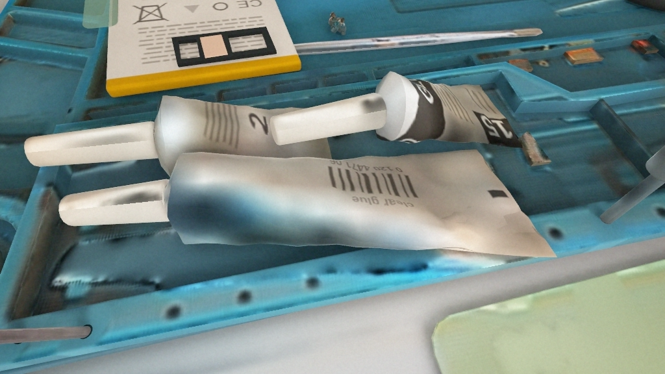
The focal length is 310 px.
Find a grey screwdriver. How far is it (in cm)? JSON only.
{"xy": [652, 180], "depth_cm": 6.5}
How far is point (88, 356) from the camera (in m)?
0.067
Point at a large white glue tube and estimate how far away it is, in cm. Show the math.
Location: (343, 207)
Edge pixels: (164, 190), (516, 203)
Span in pixels = √((516 − 164)² + (203 − 190)²) = 352 px
Actual span ≈ 8.3 cm
Distance = focal length × actual span ÷ span in pixels = 310 × 8.3 ÷ 352 = 7.3 cm
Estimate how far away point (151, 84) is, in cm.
10.5
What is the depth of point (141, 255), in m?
0.078
